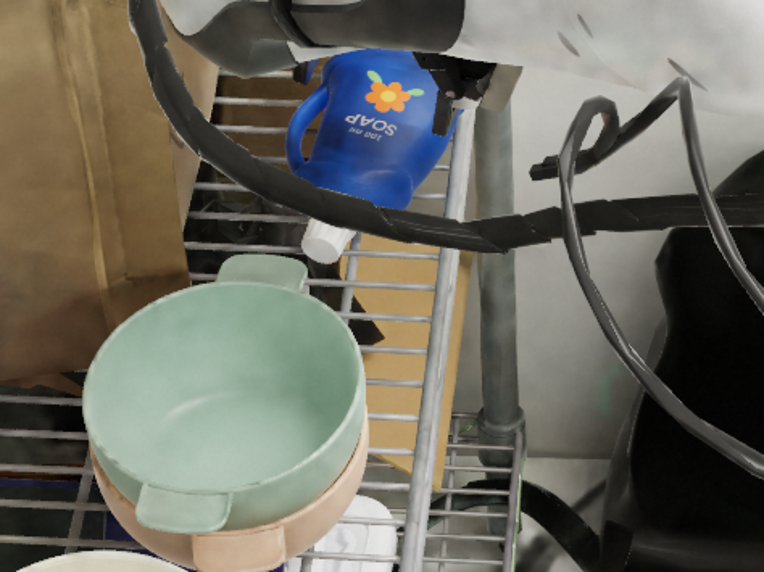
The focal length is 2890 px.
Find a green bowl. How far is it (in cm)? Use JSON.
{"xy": [161, 400], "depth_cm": 127.2}
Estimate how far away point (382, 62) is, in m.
1.41
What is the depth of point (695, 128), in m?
0.70
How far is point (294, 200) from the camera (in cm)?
85.0
